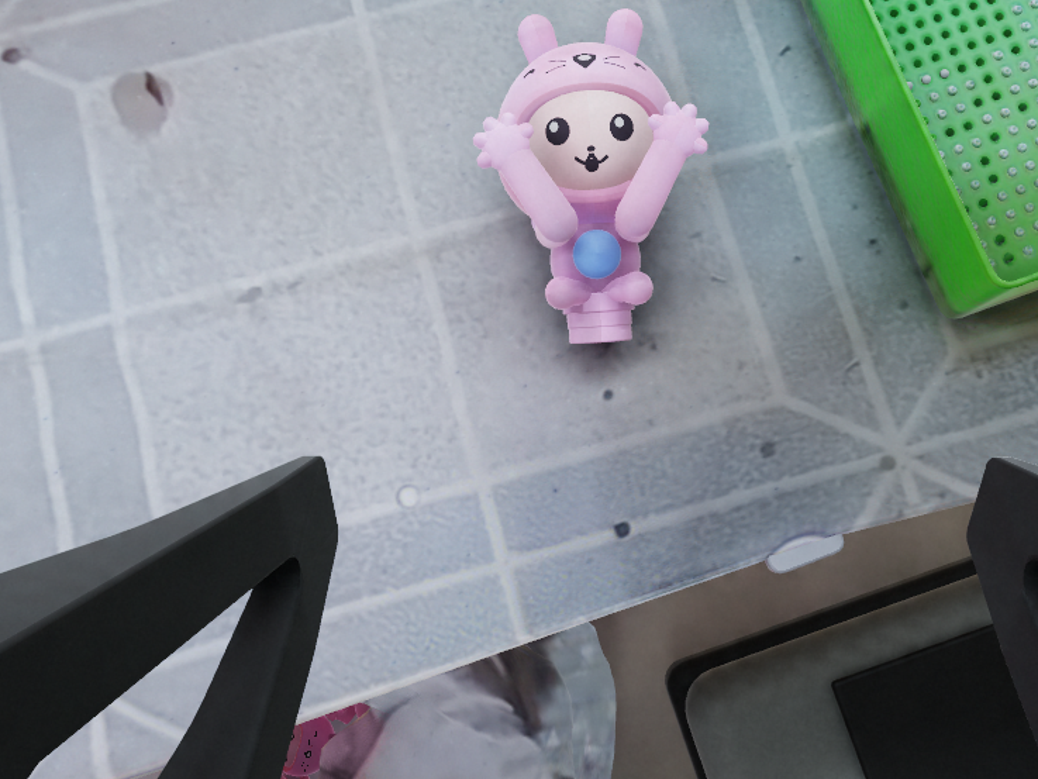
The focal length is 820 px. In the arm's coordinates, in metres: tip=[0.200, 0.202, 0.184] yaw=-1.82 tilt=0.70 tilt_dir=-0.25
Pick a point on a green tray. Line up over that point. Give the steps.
Green tray: pixel (997, 188)
Going straight down, the gripper lands at: (613, 524)
Offset right in the image ~ 0.134 m
Offset up in the image ~ 0.116 m
Image right, in the arm's axes = (cos(yaw), sin(yaw)) = (cos(-1.82), sin(-1.82)) = (-0.247, -0.969)
Image up, in the arm's axes = (-sin(yaw), cos(yaw)) = (0.969, -0.247)
Move = offset right * image right + offset up * image up = 0.134 * (-0.247, -0.969) + 0.116 * (0.969, -0.247) = (0.079, -0.158) m
New position = tip + move = (0.200, 0.202) + (0.079, -0.158) = (0.279, 0.044) m
Length of the move = sqrt(0.079**2 + (-0.158)**2) = 0.177 m
Lined up already (within 0.02 m)? 0.177 >= 0.02, so no
